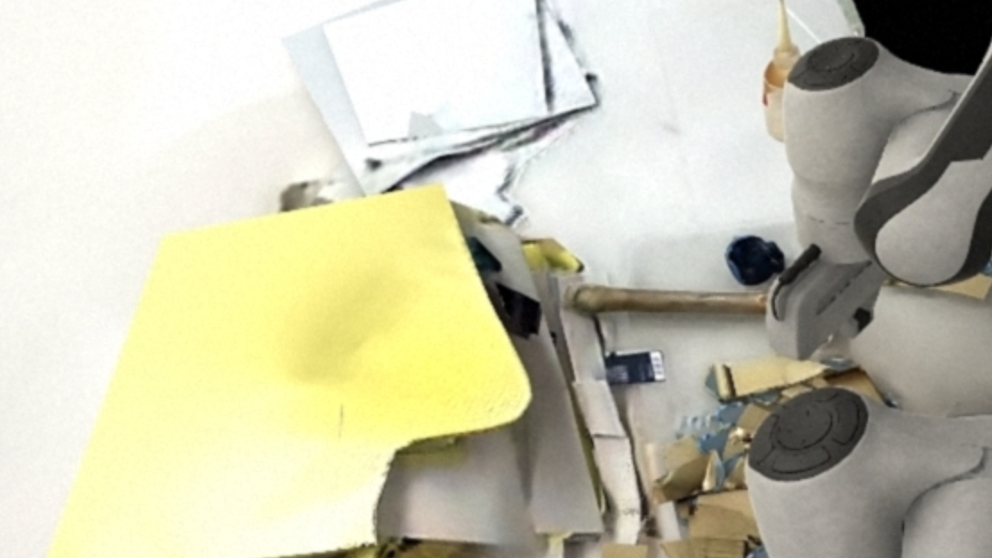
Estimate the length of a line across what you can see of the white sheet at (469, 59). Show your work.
Real span ~ 25.8 cm
Edge pixels: (350, 96), (539, 38)
Apparent span = sqrt((539 - 350)**2 + (96 - 38)**2) = 198 px
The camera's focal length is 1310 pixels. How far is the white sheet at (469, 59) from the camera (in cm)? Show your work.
Distance = focal length * real span / apparent span = 1310 * 25.8 / 198 = 170.7 cm
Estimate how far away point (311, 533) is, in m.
1.05
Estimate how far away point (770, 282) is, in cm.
136.9
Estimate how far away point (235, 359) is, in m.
1.22
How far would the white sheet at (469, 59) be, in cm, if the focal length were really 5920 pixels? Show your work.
Distance = focal length * real span / apparent span = 5920 * 25.8 / 198 = 771.4 cm
